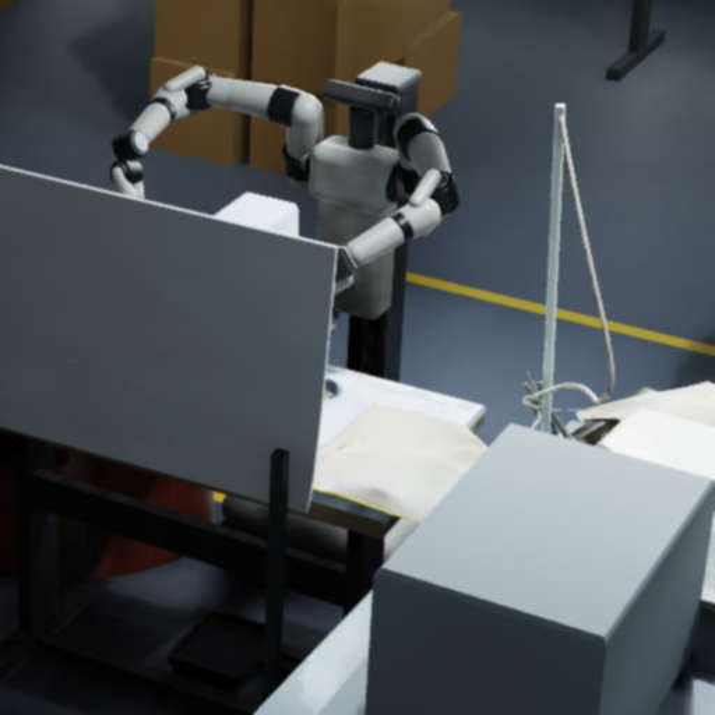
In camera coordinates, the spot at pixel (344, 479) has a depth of 13.8 ft.
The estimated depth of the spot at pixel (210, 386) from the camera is 13.7 ft.
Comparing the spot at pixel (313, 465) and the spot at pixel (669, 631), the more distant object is the spot at pixel (313, 465).
